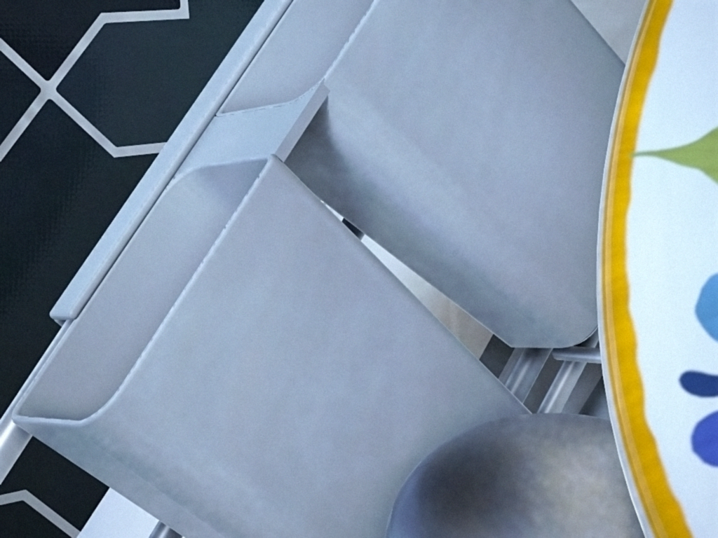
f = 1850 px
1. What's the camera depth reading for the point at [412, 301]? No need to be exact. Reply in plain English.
The z-distance from the camera to the point at [412, 301] is 41 centimeters.
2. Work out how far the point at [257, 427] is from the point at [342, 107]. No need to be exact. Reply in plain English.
The point at [257, 427] and the point at [342, 107] sit about 7 centimeters from each other.
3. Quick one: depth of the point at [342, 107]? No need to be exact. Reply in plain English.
In this image, the depth of the point at [342, 107] is roughly 40 centimeters.
